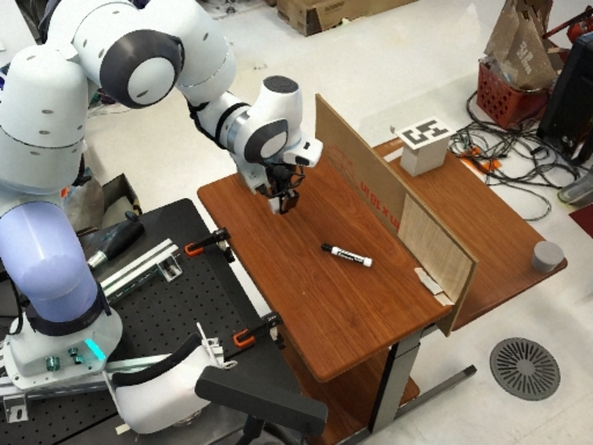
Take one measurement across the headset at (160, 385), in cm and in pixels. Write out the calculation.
Real size ≈ 18.7 cm
Edges: (117, 408), (215, 358)
Size in the image = √((215 − 117)² + (408 − 358)²) = 110 px
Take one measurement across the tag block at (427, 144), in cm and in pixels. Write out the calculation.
Real size ≈ 14.0 cm
Edges: (421, 121), (434, 167)
Size in the image = √((434 − 421)² + (167 − 121)²) = 48 px
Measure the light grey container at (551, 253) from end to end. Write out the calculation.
Real size ≈ 7.9 cm
Edges: (534, 267), (557, 244)
Size in the image = √((557 − 534)² + (267 − 244)²) = 33 px
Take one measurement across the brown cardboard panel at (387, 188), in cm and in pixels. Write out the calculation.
Real size ≈ 53.4 cm
Edges: (336, 111), (463, 301)
Size in the image = √((463 − 336)² + (301 − 111)²) = 229 px
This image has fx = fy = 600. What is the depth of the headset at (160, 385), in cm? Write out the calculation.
Distance = focal length × real size / size in the image = 600 × 18.7 / 110 = 102.0 cm
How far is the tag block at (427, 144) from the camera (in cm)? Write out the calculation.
Distance = focal length × real size / size in the image = 600 × 14.0 / 48 = 175.0 cm
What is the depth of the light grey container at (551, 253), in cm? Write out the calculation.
Distance = focal length × real size / size in the image = 600 × 7.9 / 33 = 143.6 cm
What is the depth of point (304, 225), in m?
1.435
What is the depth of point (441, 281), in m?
1.312
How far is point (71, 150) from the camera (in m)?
0.811
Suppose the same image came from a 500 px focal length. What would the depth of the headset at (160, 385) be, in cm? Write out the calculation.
Distance = focal length × real size / size in the image = 500 × 18.7 / 110 = 85.0 cm
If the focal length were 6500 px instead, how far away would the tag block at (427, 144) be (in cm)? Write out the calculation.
Distance = focal length × real size / size in the image = 6500 × 14.0 / 48 = 1895.8 cm
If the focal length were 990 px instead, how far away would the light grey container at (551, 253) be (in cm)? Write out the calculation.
Distance = focal length × real size / size in the image = 990 × 7.9 / 33 = 237.0 cm
